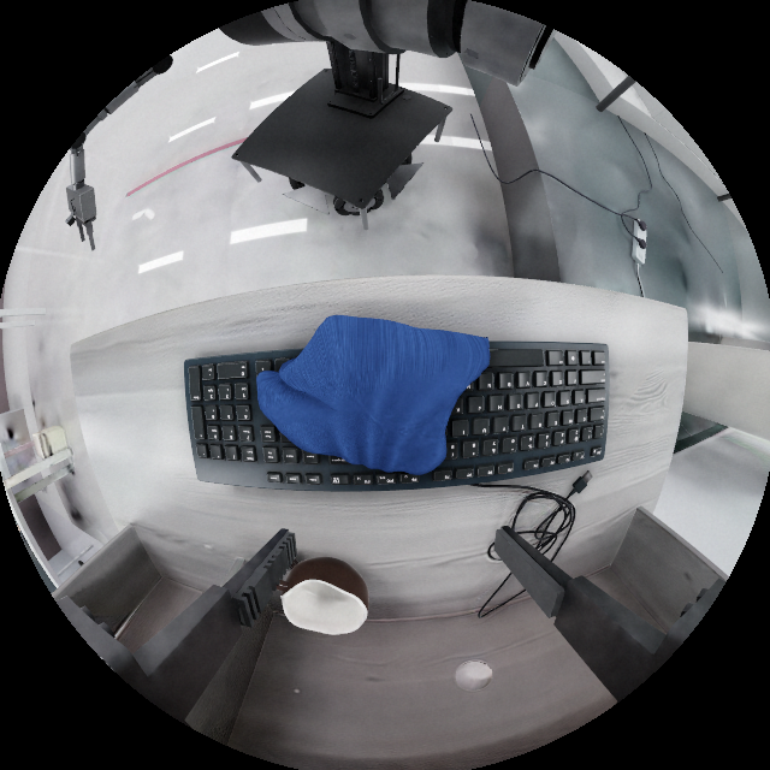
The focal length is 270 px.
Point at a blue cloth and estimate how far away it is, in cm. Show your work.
Location: (350, 401)
Opposite edges: (258, 373), (453, 407)
Span in pixels = √((453 − 258)² + (407 − 373)²) = 198 px
True span ≈ 15.8 cm
Depth = focal length × true span / span in pixels = 270 × 15.8 / 198 = 21.5 cm
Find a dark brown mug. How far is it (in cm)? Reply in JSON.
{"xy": [336, 609], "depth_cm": 26.8}
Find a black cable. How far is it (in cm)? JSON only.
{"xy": [581, 480], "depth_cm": 25.6}
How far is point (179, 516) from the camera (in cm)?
27.4
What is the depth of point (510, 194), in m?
0.781
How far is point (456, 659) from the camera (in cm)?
22.6
